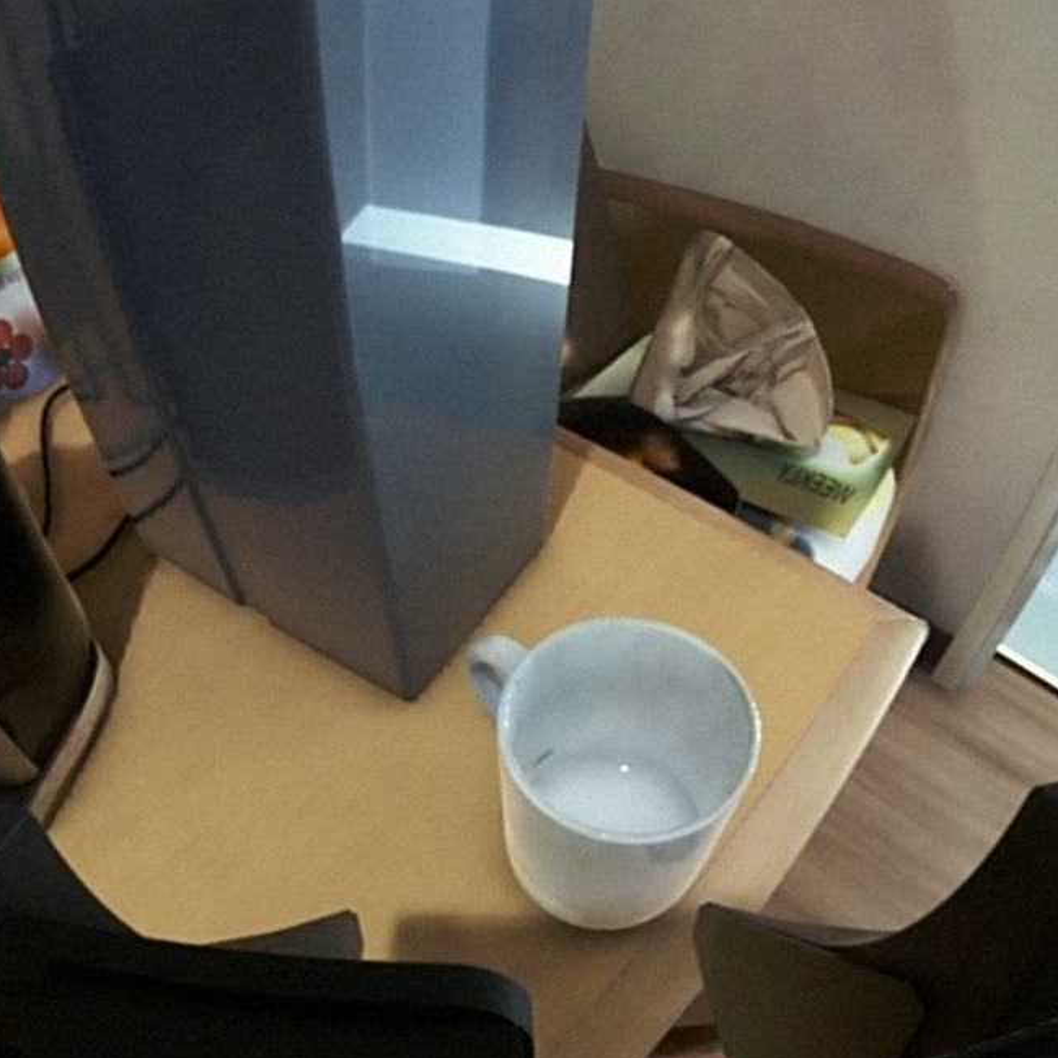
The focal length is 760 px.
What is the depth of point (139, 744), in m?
0.296
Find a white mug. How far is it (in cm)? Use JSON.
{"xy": [613, 778], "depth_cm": 28.3}
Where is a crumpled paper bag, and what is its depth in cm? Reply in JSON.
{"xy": [739, 372], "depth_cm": 85.6}
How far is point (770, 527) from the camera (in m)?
0.822
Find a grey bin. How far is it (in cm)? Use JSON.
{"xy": [365, 0], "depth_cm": 13.5}
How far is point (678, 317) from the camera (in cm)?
91.1
